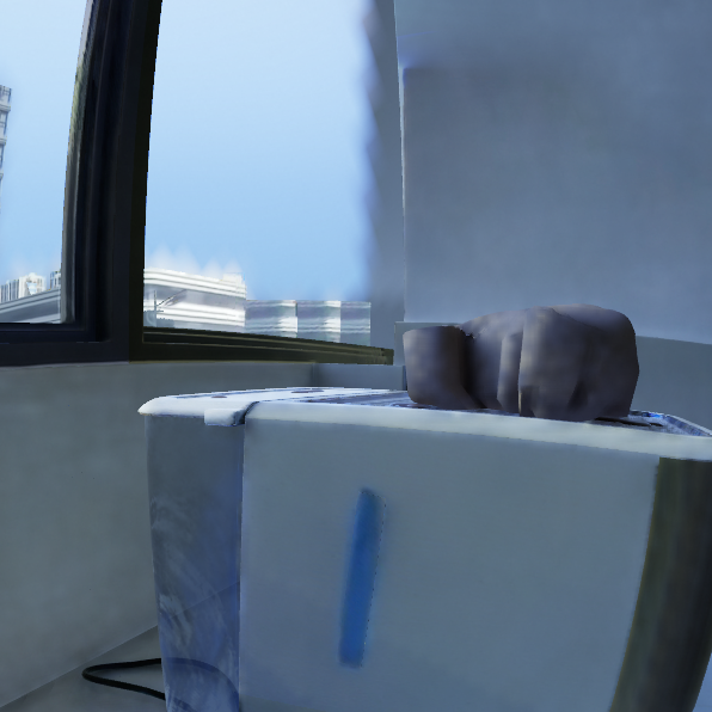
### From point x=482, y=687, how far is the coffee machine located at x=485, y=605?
0.031 m

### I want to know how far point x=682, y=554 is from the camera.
0.147 m

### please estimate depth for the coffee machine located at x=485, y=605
0.169 m

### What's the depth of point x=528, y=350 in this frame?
0.188 m

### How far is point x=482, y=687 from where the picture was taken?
0.167 m

